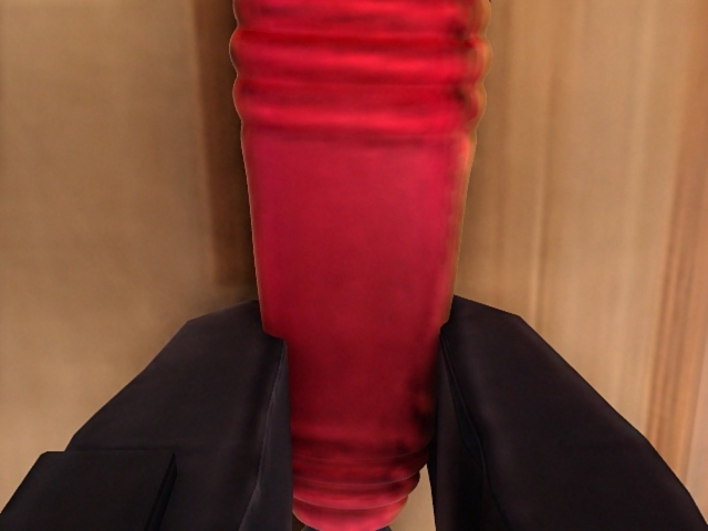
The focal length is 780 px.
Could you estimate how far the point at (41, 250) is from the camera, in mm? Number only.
106
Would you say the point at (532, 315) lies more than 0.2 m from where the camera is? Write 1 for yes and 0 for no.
0
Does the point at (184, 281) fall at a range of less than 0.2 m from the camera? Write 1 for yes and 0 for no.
1
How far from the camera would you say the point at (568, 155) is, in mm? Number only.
101
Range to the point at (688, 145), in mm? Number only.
101
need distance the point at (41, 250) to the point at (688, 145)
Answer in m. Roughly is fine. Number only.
0.09
